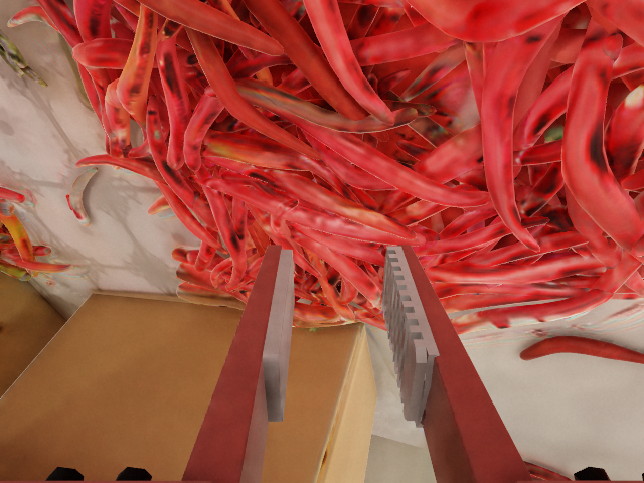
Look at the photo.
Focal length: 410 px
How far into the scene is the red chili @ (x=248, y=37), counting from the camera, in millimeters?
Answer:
120 millimeters
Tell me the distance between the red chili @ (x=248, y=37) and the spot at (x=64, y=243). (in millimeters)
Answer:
286 millimeters
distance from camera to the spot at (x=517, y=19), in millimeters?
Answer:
96 millimeters
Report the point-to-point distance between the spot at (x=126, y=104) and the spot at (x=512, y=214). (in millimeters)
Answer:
158 millimeters
